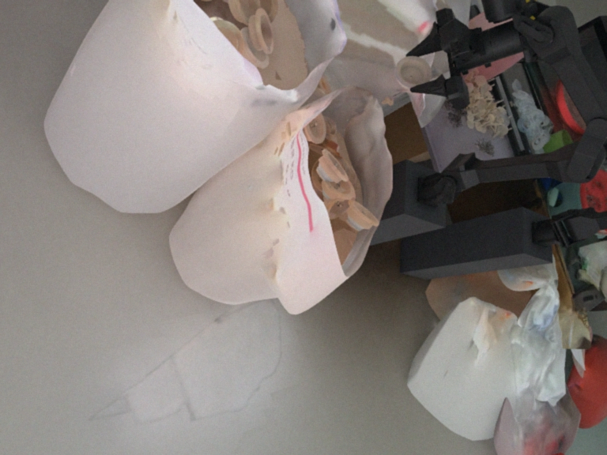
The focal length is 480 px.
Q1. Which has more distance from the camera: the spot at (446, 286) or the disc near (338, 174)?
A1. The spot at (446, 286).

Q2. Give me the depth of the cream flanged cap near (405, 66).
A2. 95.2 cm.

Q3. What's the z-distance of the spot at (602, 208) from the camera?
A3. 163.8 cm.

